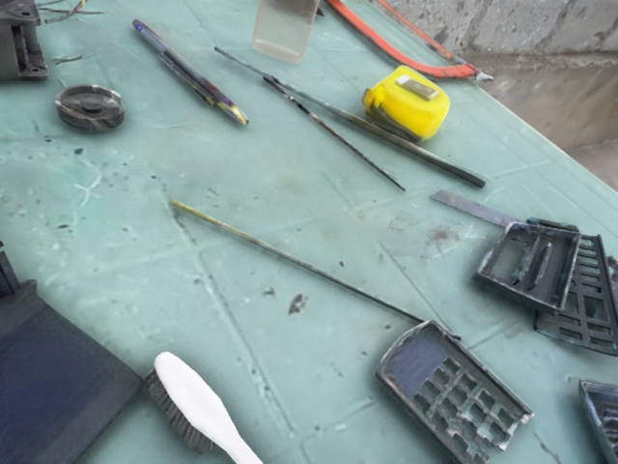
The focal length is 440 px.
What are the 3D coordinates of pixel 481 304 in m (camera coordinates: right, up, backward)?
(0.096, -0.040, -0.244)

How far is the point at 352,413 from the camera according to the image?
180 millimetres

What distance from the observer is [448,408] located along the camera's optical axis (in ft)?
0.634

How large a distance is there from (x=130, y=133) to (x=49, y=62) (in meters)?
0.087

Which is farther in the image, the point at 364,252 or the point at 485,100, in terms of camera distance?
the point at 485,100

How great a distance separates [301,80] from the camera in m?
0.369

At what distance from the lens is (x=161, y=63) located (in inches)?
12.86

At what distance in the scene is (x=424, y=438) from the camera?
7.11 inches

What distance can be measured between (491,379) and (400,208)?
12.0cm

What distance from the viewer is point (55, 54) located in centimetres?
29.6

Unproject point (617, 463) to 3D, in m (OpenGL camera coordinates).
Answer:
(0.129, -0.097, -0.183)

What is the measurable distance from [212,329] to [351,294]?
72mm

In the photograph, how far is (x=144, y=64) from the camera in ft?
1.046

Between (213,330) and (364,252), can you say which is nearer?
(213,330)

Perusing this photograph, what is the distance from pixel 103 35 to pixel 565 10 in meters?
1.450

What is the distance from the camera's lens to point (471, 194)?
1.047 feet

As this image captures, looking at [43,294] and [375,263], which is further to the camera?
[375,263]
